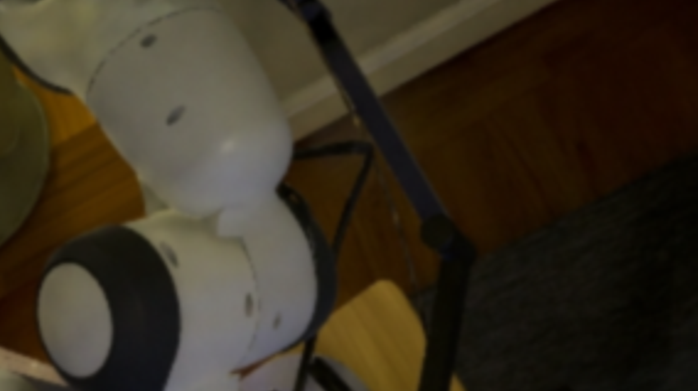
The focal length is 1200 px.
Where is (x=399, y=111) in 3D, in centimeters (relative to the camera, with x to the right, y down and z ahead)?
(9.4, -15.6, 223.7)

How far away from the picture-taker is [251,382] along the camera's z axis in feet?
4.40

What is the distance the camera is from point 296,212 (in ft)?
2.64

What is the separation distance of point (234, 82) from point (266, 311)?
14.6 cm

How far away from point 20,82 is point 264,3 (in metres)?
0.90

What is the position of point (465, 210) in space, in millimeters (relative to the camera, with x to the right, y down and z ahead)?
(207, 26, 2127)

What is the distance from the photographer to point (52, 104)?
2.56m

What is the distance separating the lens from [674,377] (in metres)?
1.90

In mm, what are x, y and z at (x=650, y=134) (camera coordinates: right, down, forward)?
(512, -105, 2042)

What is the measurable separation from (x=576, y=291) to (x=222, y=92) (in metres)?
1.38

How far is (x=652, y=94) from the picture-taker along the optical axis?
2062 mm

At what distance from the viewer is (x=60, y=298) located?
2.298 feet

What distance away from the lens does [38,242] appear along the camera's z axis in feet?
8.08

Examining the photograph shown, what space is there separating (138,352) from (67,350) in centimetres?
4.5

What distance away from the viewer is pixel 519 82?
85.15 inches

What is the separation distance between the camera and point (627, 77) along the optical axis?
2.09m

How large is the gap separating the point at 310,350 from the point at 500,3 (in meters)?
1.39
